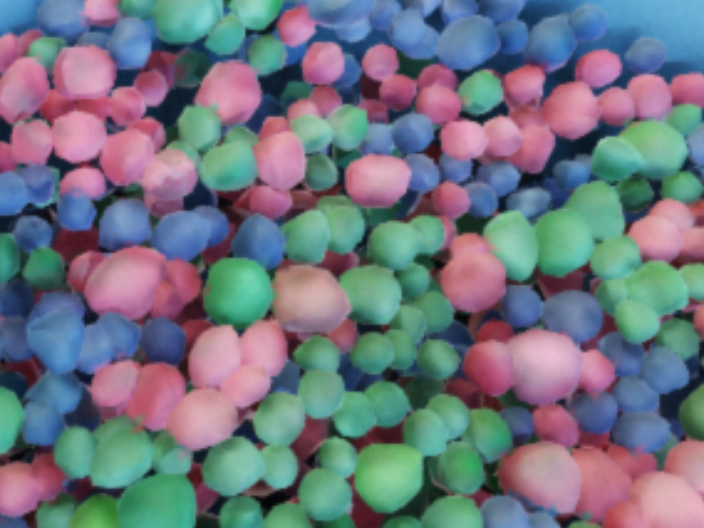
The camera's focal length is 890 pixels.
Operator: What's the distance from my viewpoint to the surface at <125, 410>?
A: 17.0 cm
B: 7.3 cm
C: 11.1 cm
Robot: B
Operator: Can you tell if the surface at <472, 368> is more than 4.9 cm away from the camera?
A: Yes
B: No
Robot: A
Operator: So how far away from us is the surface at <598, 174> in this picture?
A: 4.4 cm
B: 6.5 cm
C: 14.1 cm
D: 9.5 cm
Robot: D
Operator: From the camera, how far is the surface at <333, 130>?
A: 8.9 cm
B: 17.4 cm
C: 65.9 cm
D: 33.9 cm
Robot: A
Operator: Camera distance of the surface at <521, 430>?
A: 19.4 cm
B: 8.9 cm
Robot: B
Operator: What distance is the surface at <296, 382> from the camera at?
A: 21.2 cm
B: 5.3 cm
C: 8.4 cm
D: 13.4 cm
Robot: C
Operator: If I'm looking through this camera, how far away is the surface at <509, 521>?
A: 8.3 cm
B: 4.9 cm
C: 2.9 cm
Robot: A
